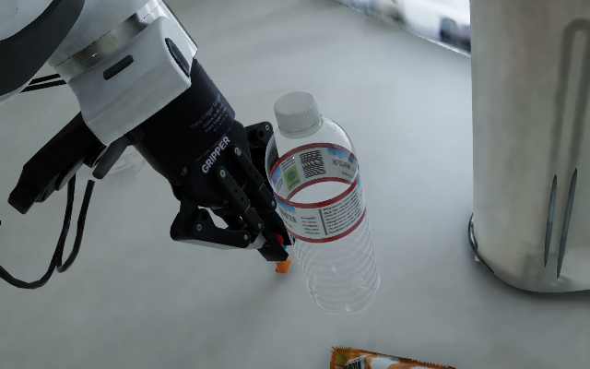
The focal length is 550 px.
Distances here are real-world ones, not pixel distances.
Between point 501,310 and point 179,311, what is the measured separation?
27.4 centimetres

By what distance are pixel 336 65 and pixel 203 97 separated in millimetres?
392

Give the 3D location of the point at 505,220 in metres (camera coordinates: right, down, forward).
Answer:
(0.150, 0.026, 0.390)

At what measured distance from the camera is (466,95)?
2.075ft

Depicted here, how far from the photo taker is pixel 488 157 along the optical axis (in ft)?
1.219

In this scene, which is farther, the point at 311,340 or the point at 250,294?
the point at 250,294

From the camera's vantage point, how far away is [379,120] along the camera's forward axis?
2.080ft

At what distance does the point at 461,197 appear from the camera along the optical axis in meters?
0.520

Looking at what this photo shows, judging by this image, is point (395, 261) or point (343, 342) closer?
point (343, 342)

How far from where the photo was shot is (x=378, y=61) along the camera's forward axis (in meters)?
0.727

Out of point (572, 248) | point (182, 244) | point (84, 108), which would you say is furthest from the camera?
point (182, 244)

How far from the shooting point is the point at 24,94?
883 mm

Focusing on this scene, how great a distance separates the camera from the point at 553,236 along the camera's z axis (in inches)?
14.77

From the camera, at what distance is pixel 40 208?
2.139 ft

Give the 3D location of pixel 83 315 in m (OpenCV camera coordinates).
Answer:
(-0.199, 0.123, 0.514)

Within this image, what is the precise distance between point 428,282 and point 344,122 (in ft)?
0.817

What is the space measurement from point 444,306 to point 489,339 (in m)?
0.042
